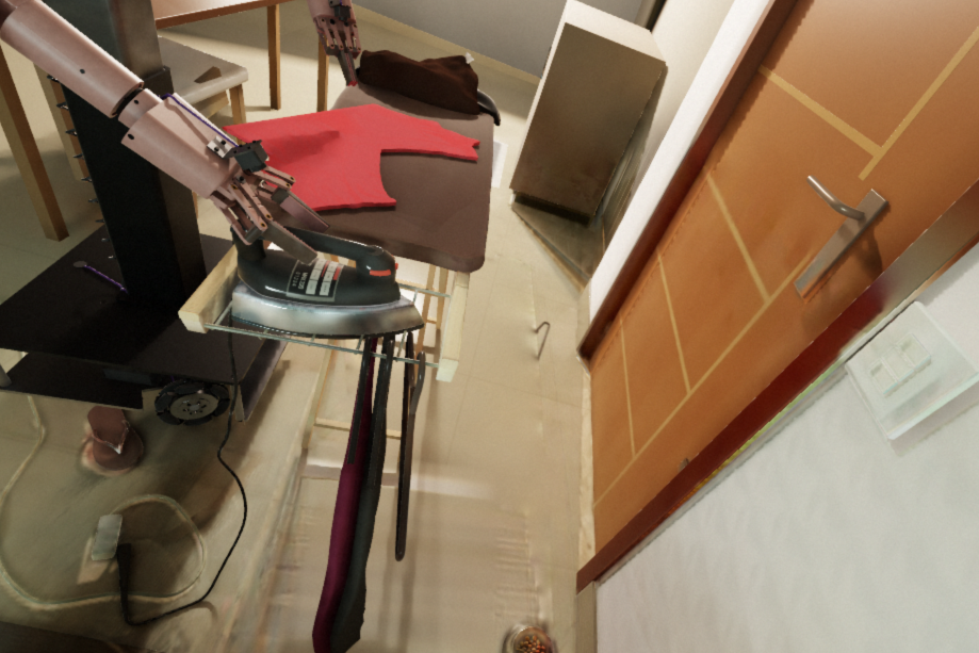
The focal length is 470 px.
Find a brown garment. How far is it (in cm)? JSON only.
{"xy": [450, 76], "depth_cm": 122.7}
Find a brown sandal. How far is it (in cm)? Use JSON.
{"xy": [113, 453], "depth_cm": 124.9}
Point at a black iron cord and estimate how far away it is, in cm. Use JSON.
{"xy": [121, 557], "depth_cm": 108.7}
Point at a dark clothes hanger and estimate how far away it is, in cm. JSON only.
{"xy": [407, 451], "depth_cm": 64.0}
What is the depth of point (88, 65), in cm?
42.6
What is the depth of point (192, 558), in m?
1.148
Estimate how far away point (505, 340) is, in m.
2.046
